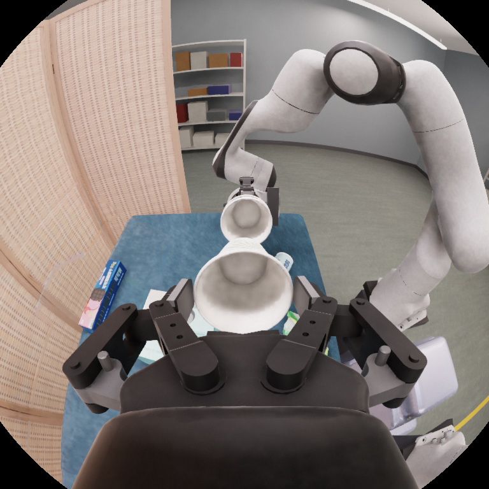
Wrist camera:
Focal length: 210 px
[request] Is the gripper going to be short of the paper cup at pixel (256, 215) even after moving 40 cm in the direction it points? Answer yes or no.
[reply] no
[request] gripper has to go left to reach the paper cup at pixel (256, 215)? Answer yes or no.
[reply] no
